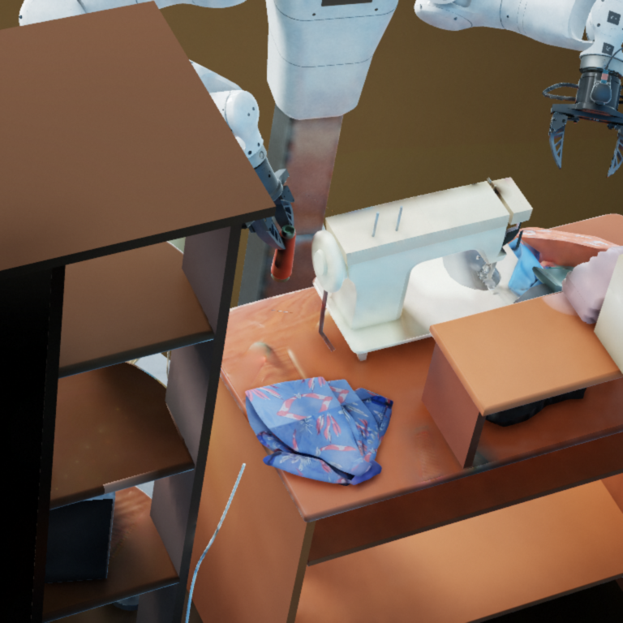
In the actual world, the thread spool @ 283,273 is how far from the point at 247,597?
About 0.61 m.
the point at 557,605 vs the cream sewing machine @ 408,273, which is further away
The point at 557,605.
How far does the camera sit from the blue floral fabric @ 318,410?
About 3.68 m.
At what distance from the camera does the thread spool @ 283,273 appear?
About 3.76 m.
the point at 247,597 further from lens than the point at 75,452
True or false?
True.
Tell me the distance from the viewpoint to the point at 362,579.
About 4.14 m.
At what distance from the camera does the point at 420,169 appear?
About 5.16 m.
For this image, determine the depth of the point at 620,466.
About 3.93 m.
